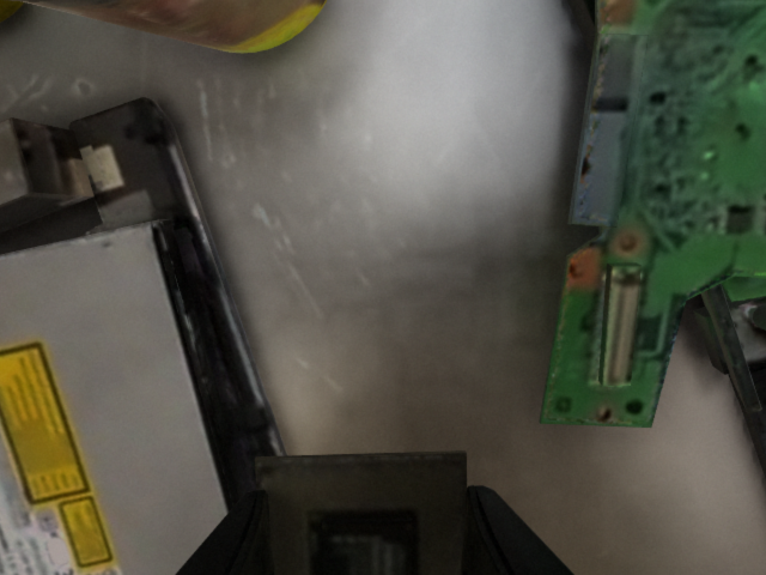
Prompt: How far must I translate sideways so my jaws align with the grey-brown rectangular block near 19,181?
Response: 8.0 cm to the left.

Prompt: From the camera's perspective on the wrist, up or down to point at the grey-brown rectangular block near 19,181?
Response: Up.

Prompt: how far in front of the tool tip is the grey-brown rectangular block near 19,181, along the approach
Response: 6.7 cm.

